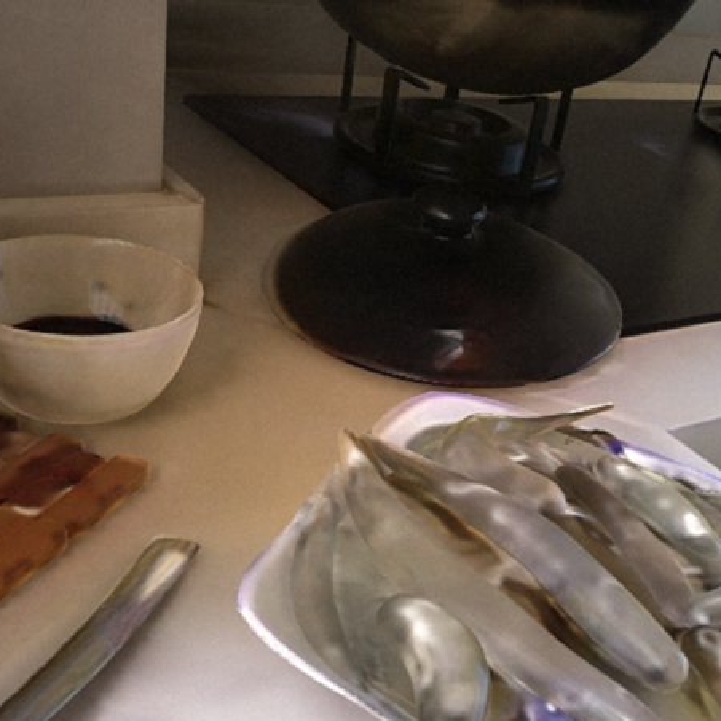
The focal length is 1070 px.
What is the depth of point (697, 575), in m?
0.332
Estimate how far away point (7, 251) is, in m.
0.449
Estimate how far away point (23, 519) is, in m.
0.367
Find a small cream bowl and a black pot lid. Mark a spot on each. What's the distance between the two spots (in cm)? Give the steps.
Small cream bowl: pixel (50, 319), depth ≈ 46.5 cm
Black pot lid: pixel (495, 300), depth ≈ 54.3 cm
Difference in the image plane ≈ 19.4 cm
Depth difference = 54.3 − 46.5 = 7.8 cm
Straight-line distance = √(difference in the image plane² + depth difference²) = √(19.4² + 7.8²) = 20.9 cm
